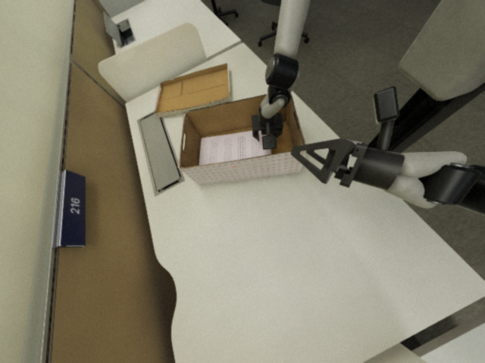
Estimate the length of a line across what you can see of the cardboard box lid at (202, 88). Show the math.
Physical size ≈ 40.6 cm
Edges: (156, 100), (228, 82)
Size in pixels = √((228 − 156)² + (100 − 82)²) = 74 px
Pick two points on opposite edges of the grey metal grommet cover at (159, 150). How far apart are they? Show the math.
Physical size ≈ 11.5 cm
Edges: (147, 154), (170, 148)
Size in pixels = √((170 − 147)² + (154 − 148)²) = 24 px
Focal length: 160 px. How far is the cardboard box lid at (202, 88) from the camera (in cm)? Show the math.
Depth = focal length × physical size ÷ size in pixels = 160 × 40.6 ÷ 74 = 87.8 cm
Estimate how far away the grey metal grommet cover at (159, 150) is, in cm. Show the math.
Depth = focal length × physical size ÷ size in pixels = 160 × 11.5 ÷ 24 = 76.7 cm
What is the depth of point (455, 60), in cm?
34.0
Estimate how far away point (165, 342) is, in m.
0.469
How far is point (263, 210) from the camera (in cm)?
53.8
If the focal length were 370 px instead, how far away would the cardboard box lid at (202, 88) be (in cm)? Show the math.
Depth = focal length × physical size ÷ size in pixels = 370 × 40.6 ÷ 74 = 203.0 cm
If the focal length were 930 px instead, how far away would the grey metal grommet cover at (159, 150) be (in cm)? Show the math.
Depth = focal length × physical size ÷ size in pixels = 930 × 11.5 ÷ 24 = 445.6 cm
